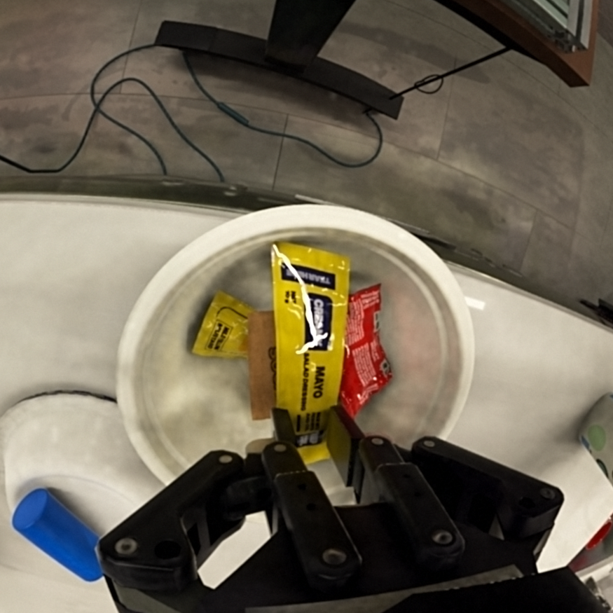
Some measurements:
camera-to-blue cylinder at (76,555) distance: 13.8 cm
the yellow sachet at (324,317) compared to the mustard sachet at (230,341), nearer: the yellow sachet
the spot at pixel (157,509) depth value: 7.9 cm
